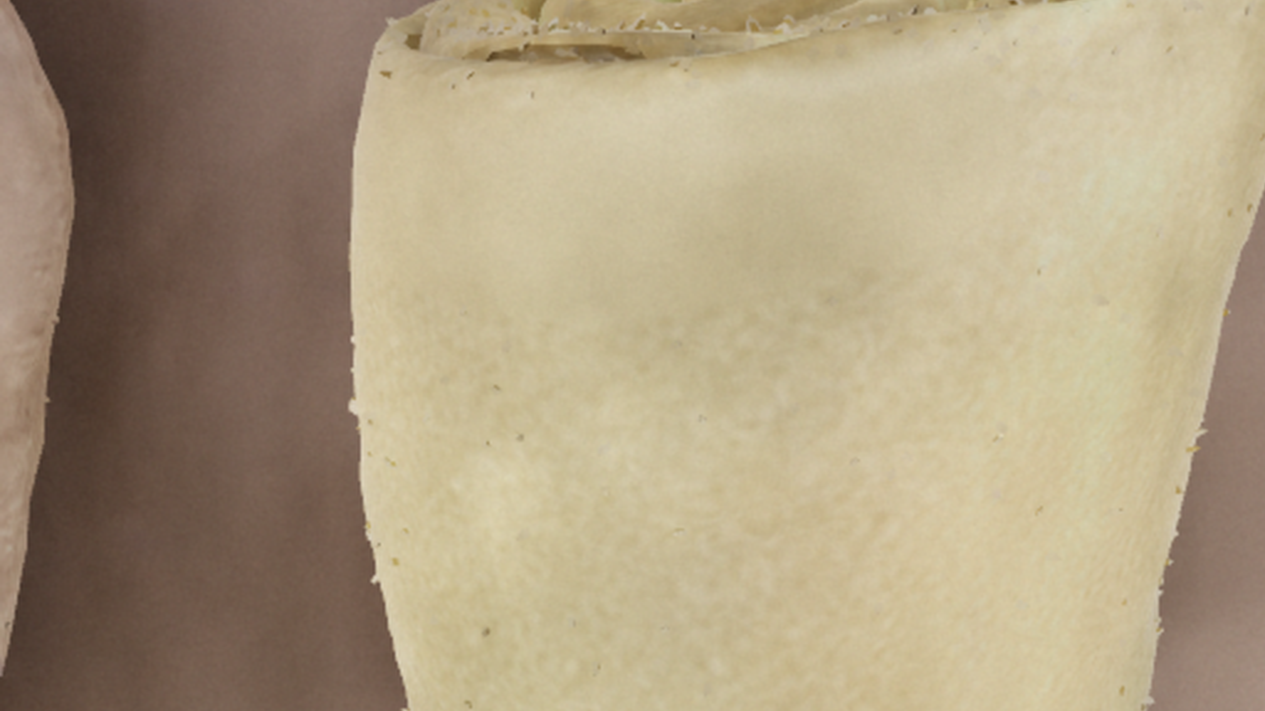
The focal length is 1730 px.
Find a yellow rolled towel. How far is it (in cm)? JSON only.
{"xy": [888, 275], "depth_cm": 12.5}
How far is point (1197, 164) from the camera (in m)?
0.133
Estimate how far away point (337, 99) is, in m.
0.206
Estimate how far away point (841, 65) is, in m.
0.121
